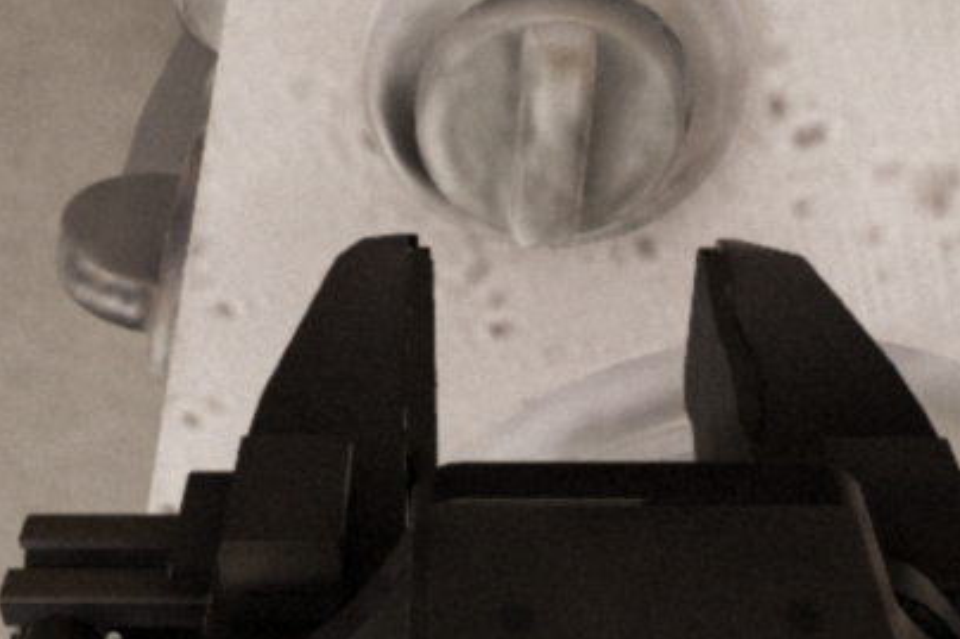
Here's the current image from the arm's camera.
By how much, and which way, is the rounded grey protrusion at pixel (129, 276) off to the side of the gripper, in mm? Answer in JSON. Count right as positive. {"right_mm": -75}
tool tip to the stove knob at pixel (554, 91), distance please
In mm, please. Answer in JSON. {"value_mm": 27}
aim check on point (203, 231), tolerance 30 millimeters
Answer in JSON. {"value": false}
